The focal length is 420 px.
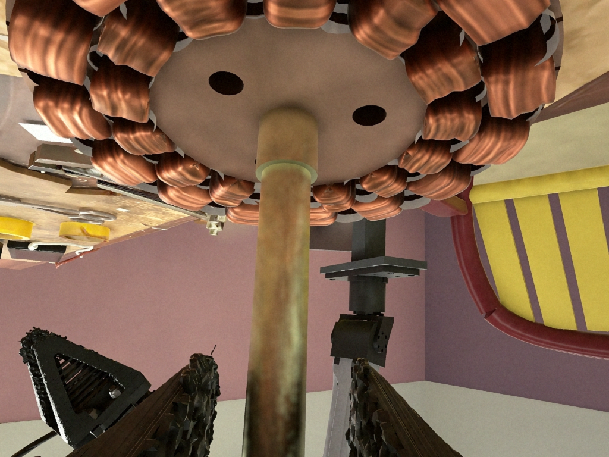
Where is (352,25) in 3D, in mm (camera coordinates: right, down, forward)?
(10, -40, 83)

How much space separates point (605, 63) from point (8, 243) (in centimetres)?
64.2

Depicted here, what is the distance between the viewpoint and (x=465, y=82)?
0.092m

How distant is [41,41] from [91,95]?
17 mm

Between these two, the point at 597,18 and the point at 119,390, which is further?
the point at 119,390

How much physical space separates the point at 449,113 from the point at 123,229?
1.335 feet

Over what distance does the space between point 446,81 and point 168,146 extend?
3.12 inches

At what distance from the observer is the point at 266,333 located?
91 millimetres

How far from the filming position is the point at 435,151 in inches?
4.85

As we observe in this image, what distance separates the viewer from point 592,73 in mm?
136

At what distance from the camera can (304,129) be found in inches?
4.31

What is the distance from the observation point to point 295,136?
107mm

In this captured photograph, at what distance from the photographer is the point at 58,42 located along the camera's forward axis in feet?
0.279

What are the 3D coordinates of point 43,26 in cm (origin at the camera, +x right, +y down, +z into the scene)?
(-5.2, -4.0, 8.3)

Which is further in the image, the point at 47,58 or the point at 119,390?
the point at 119,390

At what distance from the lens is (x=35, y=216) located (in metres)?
0.396

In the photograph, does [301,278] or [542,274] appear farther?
[542,274]
